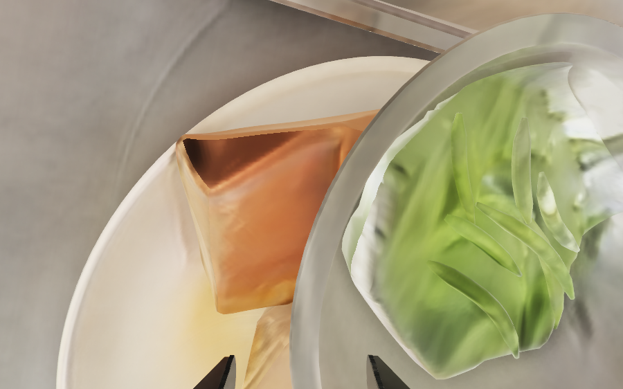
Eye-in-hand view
Determine whether the point at (180,181) or the point at (373,54) is closer to the camera.
the point at (180,181)
Determine whether the point at (254,22) or the point at (313,10) is closer to the camera.
the point at (313,10)
Estimate the distance between the camera and the point at (104,261). (in centimeters)
22.7 cm
what is distance of the point at (459,350) to the camera
(in centimeters)
21.5 cm
Tell me how far into the scene the point at (349,224) sits, measured from the camera. (in centimeters)
21.5 cm
